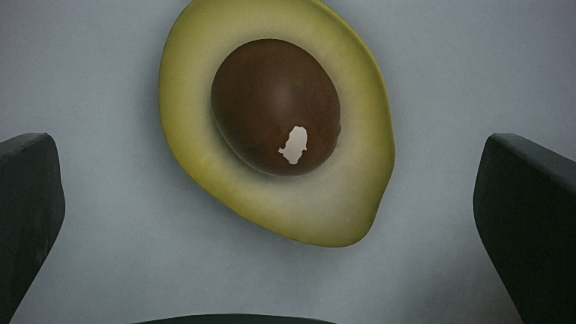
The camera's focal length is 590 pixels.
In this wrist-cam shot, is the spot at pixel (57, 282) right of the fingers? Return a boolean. False
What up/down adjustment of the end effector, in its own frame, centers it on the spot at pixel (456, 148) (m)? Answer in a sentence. The up/down move of the end effector in its own frame that lines it up with the spot at pixel (456, 148) is 0.024 m down.
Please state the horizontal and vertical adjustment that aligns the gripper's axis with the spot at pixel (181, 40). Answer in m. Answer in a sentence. The alignment correction needed for the spot at pixel (181, 40) in gripper coordinates is 0.024 m to the left and 0.024 m up.
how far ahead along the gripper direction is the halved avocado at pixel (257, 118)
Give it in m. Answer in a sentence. Along the gripper's pointing direction, the halved avocado at pixel (257, 118) lies ahead of the fingertips by 0.017 m.
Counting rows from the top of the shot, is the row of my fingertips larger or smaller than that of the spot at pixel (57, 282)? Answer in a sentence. The row number is smaller for the fingertips.
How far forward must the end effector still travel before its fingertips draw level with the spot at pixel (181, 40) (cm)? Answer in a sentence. Along the gripper's pointing direction, the spot at pixel (181, 40) lies ahead of the fingertips by 3.3 cm.
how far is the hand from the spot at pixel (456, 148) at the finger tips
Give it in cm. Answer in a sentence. From the end effector fingertips to the spot at pixel (456, 148) it is 9.5 cm.
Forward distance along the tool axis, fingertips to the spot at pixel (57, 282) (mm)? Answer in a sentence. For the fingertips to be even with the spot at pixel (57, 282), the arm must advance 71 mm.
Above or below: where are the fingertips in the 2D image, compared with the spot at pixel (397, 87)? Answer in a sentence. In the 2D image, the fingertips are below the spot at pixel (397, 87).
